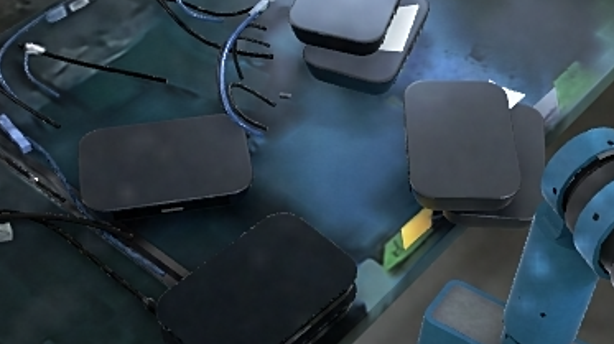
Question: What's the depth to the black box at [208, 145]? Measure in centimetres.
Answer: 105.8 cm

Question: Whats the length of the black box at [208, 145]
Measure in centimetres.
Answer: 16.5 cm

